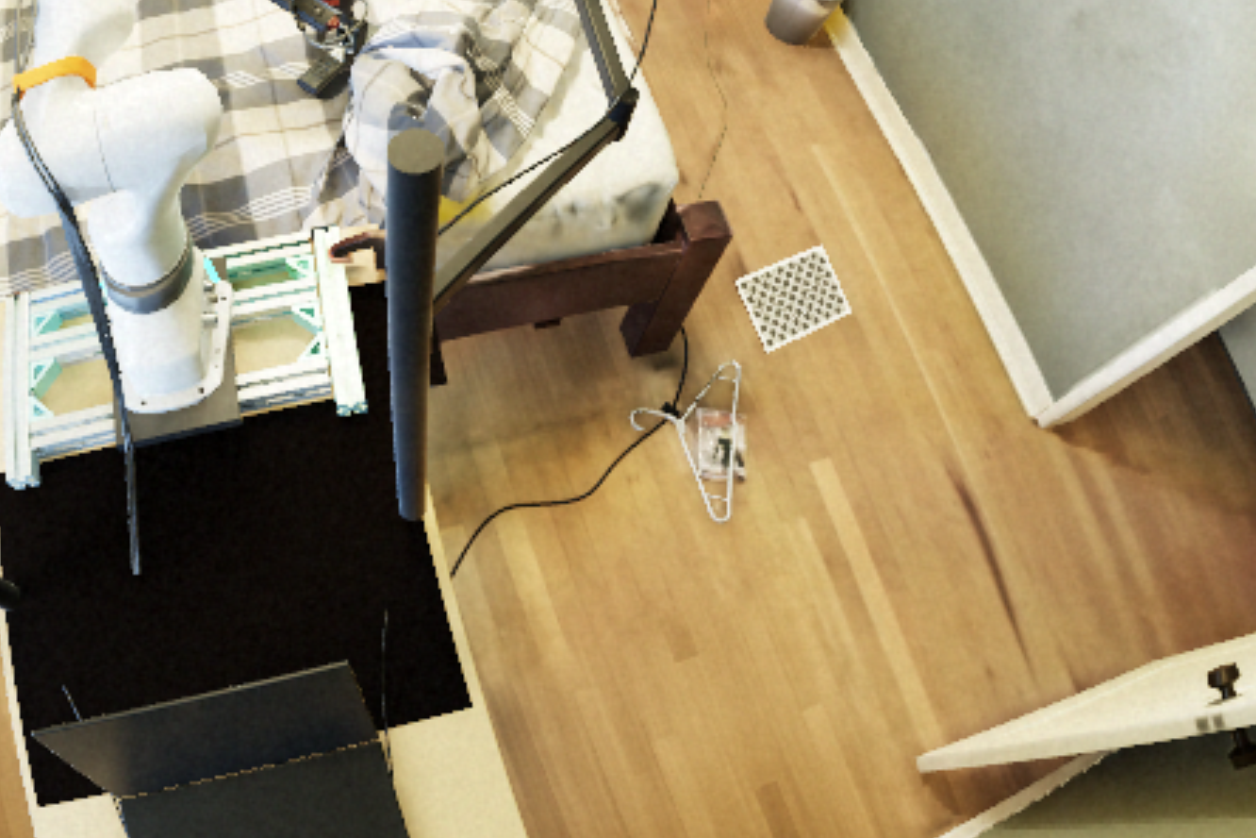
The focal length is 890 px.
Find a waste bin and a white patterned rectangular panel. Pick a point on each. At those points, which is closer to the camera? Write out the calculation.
Waste bin: pixel (790, 15), depth ≈ 254.2 cm
White patterned rectangular panel: pixel (796, 281), depth ≈ 225.1 cm
Depths: 225.1 < 254.2
Closer: white patterned rectangular panel
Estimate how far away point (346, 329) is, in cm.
106.3
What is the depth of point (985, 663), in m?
2.109
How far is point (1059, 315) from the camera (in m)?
2.271
